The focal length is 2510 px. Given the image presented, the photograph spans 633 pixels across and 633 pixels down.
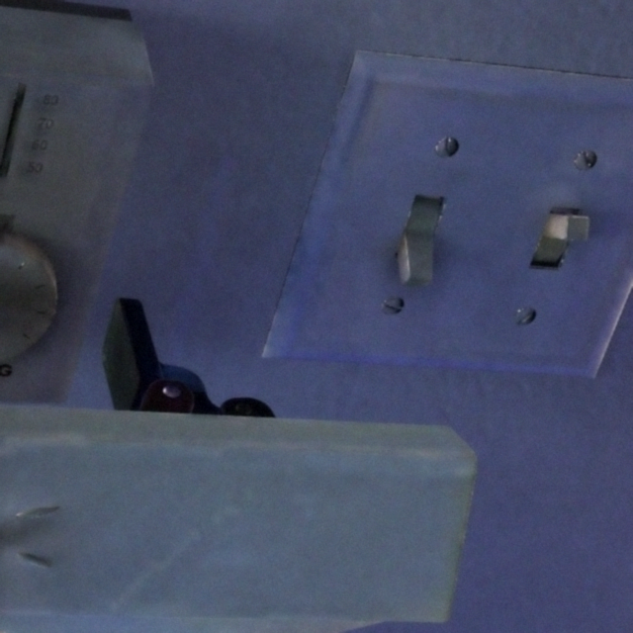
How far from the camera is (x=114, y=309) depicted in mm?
688

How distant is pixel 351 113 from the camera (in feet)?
2.410

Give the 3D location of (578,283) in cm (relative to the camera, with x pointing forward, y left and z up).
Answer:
(79.5, -8.3, 1.0)

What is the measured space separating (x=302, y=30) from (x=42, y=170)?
92 millimetres

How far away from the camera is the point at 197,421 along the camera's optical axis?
1.661 feet

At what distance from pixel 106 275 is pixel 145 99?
0.097m

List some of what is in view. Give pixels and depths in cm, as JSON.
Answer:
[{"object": "light switch toggle", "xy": [415, 237], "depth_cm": 76.5}]

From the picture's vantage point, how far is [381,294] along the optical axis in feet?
2.554

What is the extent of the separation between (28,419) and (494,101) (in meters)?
0.286

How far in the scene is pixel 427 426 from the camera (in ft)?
1.729

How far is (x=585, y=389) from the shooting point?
83.1 cm

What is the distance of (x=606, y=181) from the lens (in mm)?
772

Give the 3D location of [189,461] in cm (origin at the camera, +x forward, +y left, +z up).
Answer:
(49.3, 2.5, -2.8)

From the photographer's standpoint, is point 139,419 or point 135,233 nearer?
point 139,419

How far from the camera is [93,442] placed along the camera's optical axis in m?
0.487

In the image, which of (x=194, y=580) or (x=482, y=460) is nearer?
(x=194, y=580)

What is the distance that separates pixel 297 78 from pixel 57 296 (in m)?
0.095

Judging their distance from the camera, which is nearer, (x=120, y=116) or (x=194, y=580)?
(x=194, y=580)
